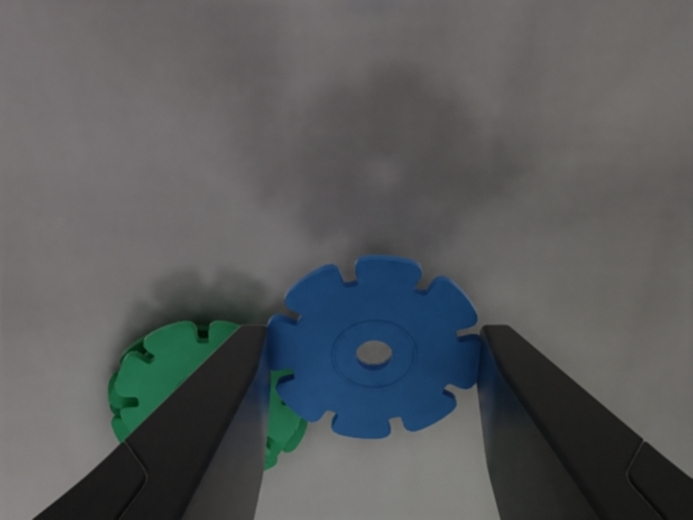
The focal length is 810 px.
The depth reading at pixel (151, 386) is 14.2 centimetres.
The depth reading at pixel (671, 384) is 15.3 centimetres.
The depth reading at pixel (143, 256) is 13.7 centimetres.
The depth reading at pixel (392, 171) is 13.0 centimetres.
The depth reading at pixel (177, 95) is 12.3 centimetres.
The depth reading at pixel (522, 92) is 12.4 centimetres.
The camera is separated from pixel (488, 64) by 12.1 centimetres.
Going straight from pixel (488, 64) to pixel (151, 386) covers 7.9 centimetres.
